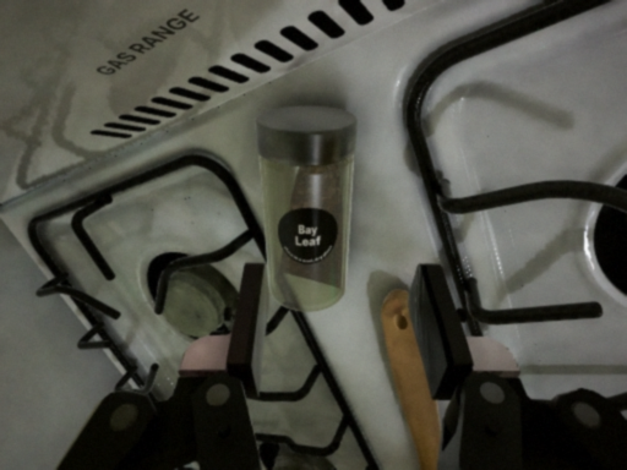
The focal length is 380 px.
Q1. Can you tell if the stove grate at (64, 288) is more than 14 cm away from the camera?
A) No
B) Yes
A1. B

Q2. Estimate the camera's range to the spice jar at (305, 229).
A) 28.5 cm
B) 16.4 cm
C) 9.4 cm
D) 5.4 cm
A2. B

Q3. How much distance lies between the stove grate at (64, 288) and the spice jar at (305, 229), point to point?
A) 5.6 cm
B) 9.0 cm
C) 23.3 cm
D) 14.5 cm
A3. C

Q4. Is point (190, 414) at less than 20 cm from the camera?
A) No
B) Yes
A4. B

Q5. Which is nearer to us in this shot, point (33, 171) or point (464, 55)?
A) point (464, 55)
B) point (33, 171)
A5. A

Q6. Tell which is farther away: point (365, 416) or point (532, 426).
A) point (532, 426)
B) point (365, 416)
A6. B

